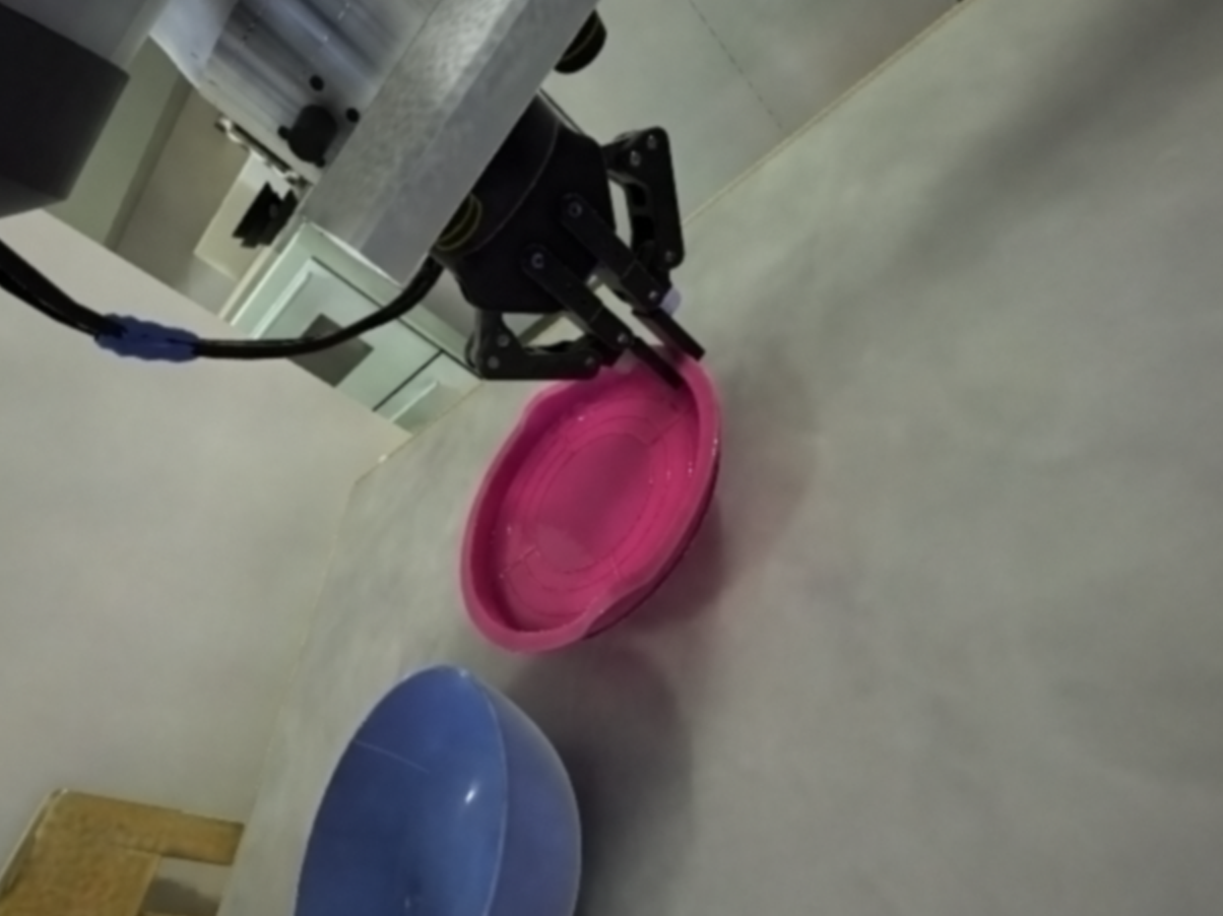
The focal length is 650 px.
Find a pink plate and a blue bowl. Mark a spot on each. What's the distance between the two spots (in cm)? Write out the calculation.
Pink plate: pixel (591, 481), depth: about 34.9 cm
Blue bowl: pixel (461, 838), depth: about 33.3 cm
Difference across the image: about 19.6 cm
Depth difference = 34.9 - 33.3 = 1.6 cm
Straight-line distance = sqrt(difference across the image^2 + depth difference^2) = sqrt(19.6^2 + 1.6^2) = 19.7 cm
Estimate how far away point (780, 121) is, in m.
1.65
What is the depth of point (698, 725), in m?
0.27
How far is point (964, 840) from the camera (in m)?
0.19
